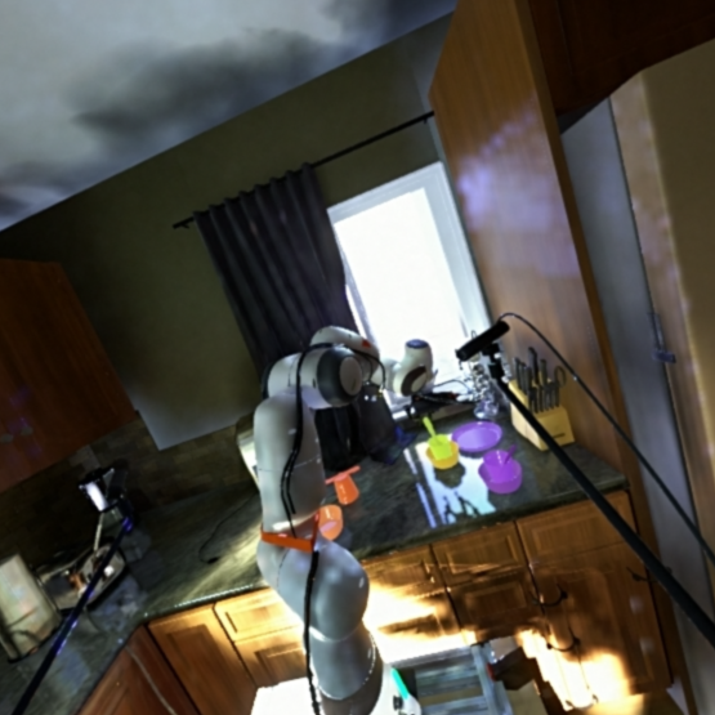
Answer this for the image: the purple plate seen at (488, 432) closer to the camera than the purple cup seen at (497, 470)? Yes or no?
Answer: No
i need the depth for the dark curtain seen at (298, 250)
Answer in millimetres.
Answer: 1249
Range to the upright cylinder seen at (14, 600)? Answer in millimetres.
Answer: 926
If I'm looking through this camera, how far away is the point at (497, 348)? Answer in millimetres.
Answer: 644
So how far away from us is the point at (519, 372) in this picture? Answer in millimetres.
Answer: 962
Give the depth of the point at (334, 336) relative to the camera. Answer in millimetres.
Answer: 617
